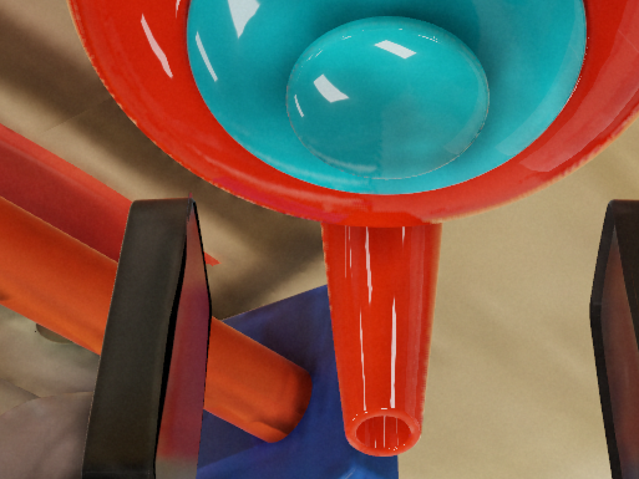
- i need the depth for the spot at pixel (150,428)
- 4.5in
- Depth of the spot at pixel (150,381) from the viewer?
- 4.6in
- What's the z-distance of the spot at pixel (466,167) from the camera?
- 7.1in
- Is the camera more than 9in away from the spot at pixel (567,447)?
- yes
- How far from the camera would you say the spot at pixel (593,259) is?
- 13.5in
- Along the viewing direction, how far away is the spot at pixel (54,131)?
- 12.3in
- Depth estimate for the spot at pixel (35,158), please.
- 12.6in
